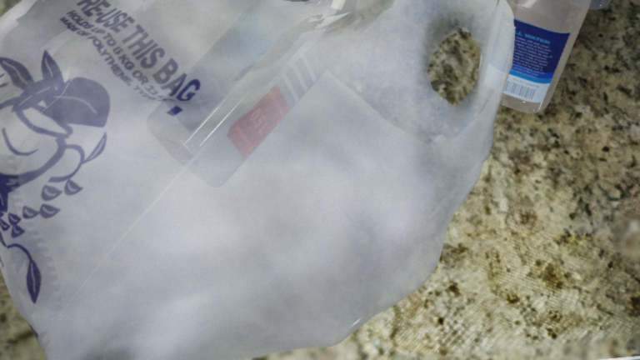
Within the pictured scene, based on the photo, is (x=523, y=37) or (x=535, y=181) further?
(x=535, y=181)

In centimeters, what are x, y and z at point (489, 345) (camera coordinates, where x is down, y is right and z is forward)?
(12.1, 12.4, 66.5)

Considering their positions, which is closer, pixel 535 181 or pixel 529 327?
pixel 529 327

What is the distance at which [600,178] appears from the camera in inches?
28.44

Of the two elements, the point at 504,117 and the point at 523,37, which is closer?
the point at 523,37

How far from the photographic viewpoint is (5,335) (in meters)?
0.673

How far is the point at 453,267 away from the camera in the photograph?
2.268 feet

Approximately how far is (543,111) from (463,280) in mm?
165

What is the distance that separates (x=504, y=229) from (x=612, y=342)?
4.52 inches

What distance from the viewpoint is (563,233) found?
702mm

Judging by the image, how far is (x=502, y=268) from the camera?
2.265ft

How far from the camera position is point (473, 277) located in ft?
2.256

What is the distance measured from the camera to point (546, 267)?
0.690m

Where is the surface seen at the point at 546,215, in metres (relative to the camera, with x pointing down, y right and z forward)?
(0.028, 0.177, 0.709)

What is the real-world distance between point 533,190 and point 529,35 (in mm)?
130

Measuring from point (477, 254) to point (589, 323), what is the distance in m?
0.096

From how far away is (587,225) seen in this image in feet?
2.313

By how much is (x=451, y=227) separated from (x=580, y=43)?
0.686 ft

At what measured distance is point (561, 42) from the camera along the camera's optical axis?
651mm

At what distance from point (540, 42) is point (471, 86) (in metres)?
0.111

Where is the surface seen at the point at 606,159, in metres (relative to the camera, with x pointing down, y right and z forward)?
(-0.016, 0.230, 0.730)
